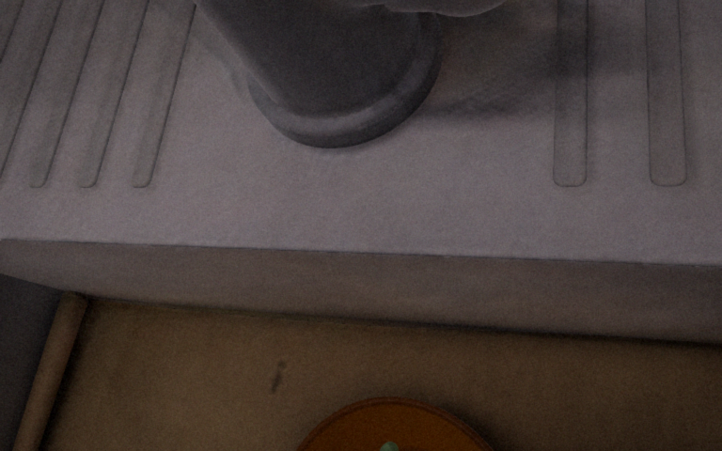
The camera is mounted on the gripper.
Question: Find the depth of pixel [136, 421].
Answer: 245 millimetres

Question: Find the depth of pixel [245, 443].
Answer: 225 millimetres

Question: Find the depth of pixel [164, 287].
Answer: 216 millimetres

